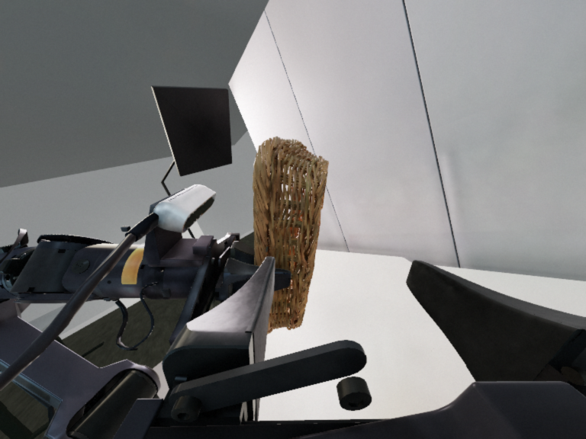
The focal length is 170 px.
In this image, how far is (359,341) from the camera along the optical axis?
0.42 metres

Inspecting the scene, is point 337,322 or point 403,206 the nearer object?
point 337,322

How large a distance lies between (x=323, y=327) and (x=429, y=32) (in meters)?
0.78

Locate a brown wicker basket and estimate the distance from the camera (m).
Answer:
(302, 252), 0.197 m

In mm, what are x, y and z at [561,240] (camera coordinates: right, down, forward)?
(611, 48, 391)

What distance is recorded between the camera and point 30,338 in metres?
0.26

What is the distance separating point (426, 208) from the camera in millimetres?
547

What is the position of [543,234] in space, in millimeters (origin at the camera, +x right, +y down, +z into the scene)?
(590, 35, 406)

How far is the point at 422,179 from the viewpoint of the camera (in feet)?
1.72

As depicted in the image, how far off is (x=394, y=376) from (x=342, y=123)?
706 millimetres

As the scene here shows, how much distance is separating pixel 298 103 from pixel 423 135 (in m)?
0.47

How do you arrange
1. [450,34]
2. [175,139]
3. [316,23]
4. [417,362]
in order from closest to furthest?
[417,362] < [450,34] < [316,23] < [175,139]

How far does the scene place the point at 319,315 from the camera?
1.769ft

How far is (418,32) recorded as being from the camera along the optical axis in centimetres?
40.8

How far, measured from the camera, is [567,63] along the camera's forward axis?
0.31m

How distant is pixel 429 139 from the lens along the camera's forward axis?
0.47 metres

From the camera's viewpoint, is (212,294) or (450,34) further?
(450,34)

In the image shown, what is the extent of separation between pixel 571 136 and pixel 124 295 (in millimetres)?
758
